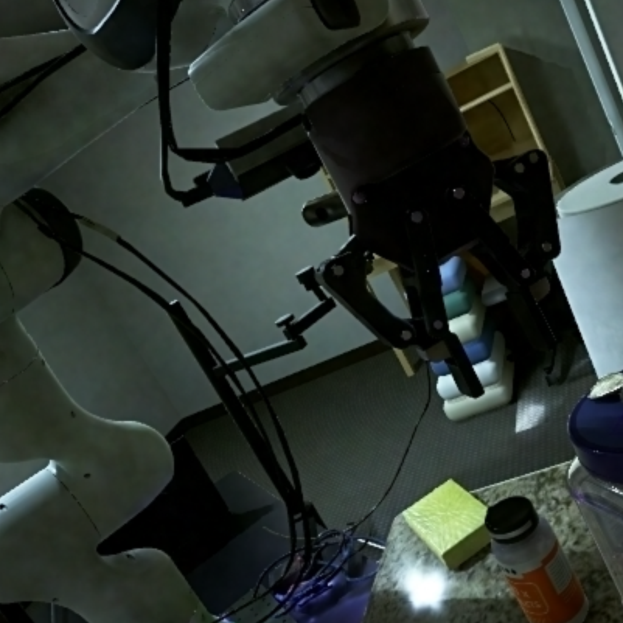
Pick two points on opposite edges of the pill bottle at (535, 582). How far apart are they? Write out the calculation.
Real size ≈ 4.9 cm
Edges: (514, 594), (569, 565)
Size in pixels = √((569 − 514)² + (594 − 565)²) = 62 px
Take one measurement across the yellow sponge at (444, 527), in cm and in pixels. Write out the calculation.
Real size ≈ 7.2 cm
Edges: (424, 543), (479, 502)
Size in pixels = √((479 − 424)² + (543 − 502)²) = 69 px
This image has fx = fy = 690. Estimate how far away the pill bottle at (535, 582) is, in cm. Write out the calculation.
Depth = focal length × real size / size in pixels = 690 × 4.9 / 62 = 54.5 cm
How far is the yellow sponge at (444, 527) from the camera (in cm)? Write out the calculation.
Depth = focal length × real size / size in pixels = 690 × 7.2 / 69 = 72.0 cm
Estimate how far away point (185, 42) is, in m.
0.362
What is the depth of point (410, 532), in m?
0.765
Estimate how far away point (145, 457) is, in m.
0.828
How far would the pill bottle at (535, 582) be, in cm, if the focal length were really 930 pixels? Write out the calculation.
Depth = focal length × real size / size in pixels = 930 × 4.9 / 62 = 73.5 cm
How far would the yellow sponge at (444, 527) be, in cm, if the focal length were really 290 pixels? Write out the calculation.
Depth = focal length × real size / size in pixels = 290 × 7.2 / 69 = 30.3 cm
